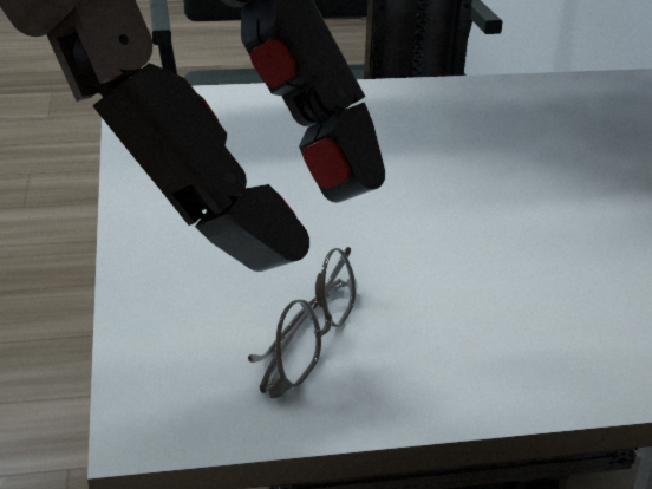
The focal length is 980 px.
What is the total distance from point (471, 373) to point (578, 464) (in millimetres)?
779

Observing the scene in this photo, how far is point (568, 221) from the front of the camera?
831 millimetres

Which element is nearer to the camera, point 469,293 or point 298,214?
point 469,293

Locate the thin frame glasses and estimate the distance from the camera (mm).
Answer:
[305,354], 637 mm

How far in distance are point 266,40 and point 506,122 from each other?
46.4 centimetres

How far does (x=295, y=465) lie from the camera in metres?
0.575

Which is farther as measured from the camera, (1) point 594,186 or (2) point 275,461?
(1) point 594,186

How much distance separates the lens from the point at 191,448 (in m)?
0.576

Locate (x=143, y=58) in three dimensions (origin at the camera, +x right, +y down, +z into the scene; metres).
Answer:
(-0.099, -0.101, 0.530)

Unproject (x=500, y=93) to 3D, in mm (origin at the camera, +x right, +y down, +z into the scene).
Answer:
(192, -166, 1079)

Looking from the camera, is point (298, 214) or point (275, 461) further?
point (298, 214)

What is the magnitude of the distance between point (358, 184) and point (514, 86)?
1.780ft

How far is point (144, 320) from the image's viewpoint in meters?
0.686

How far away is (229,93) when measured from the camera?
1056mm

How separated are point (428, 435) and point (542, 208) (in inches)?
12.68

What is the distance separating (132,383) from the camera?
0.626 meters

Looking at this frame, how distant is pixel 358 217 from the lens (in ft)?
2.707

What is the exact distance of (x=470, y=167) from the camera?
91.7 cm
